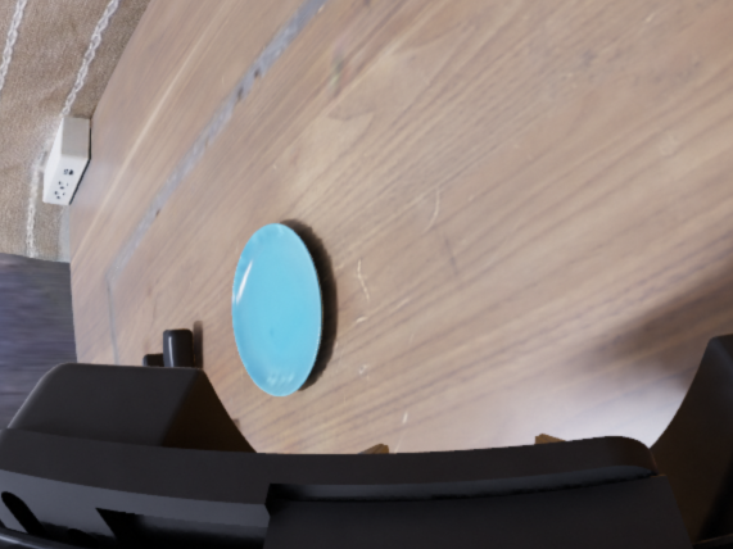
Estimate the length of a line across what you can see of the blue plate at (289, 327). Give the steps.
Real size ≈ 9.9 cm
Edges: (277, 223), (277, 396)
Size in the image = 396 − 223 = 173 px
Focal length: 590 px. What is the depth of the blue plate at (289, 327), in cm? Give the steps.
Depth = focal length × real size ÷ size in the image = 590 × 9.9 ÷ 173 = 33.8 cm
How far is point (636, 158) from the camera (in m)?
0.192
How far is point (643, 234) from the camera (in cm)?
18.7
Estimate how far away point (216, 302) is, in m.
0.391
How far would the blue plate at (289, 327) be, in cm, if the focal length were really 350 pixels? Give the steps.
Depth = focal length × real size ÷ size in the image = 350 × 9.9 ÷ 173 = 20.0 cm
